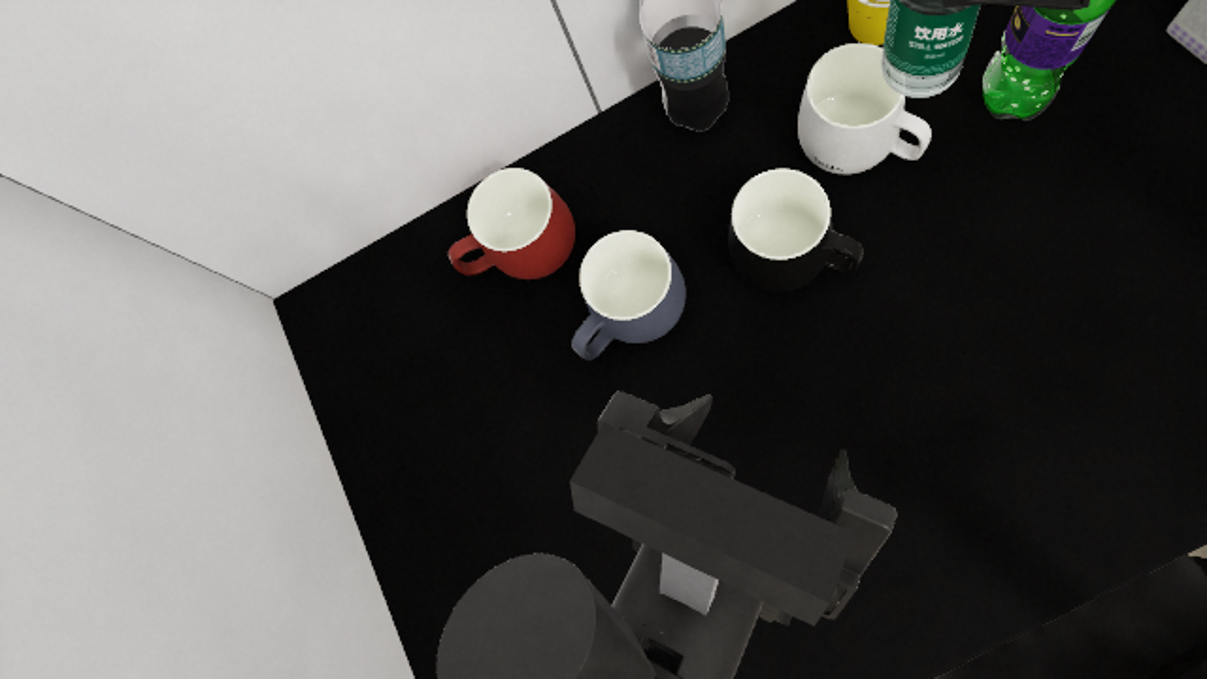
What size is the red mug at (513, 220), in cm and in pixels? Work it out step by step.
Physical size ~ 10.2 cm
Edges: (509, 275), (517, 167)
Size in pixels = sqrt((517 - 509)**2 + (275 - 167)**2) = 108 px
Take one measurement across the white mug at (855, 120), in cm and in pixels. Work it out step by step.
Physical size ~ 11.1 cm
Edges: (818, 60), (880, 161)
Size in pixels = sqrt((880 - 818)**2 + (161 - 60)**2) = 119 px
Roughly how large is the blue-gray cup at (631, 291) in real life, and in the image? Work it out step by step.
Physical size ~ 10.2 cm
Edges: (626, 342), (638, 232)
Size in pixels = sqrt((638 - 626)**2 + (342 - 232)**2) = 111 px
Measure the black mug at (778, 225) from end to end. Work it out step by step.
Physical size ~ 10.9 cm
Edges: (748, 181), (813, 278)
Size in pixels = sqrt((813 - 748)**2 + (278 - 181)**2) = 117 px
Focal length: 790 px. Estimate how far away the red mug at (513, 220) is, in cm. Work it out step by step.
Distance = focal length * physical size / size in pixels = 790 * 10.2 / 108 = 74.6 cm
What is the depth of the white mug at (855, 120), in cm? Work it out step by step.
Distance = focal length * physical size / size in pixels = 790 * 11.1 / 119 = 73.7 cm
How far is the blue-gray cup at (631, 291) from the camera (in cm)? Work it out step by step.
Distance = focal length * physical size / size in pixels = 790 * 10.2 / 111 = 72.6 cm
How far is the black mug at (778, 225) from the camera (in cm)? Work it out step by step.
Distance = focal length * physical size / size in pixels = 790 * 10.9 / 117 = 73.6 cm
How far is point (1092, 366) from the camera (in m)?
0.674
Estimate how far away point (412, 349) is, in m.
0.810
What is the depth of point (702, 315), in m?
0.754
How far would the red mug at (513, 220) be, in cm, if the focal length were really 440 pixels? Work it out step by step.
Distance = focal length * physical size / size in pixels = 440 * 10.2 / 108 = 41.6 cm
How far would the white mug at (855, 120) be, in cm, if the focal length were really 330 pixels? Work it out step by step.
Distance = focal length * physical size / size in pixels = 330 * 11.1 / 119 = 30.8 cm
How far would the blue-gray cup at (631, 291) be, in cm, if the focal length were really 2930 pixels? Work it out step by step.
Distance = focal length * physical size / size in pixels = 2930 * 10.2 / 111 = 269.2 cm
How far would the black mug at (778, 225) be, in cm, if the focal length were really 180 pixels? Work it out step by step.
Distance = focal length * physical size / size in pixels = 180 * 10.9 / 117 = 16.8 cm
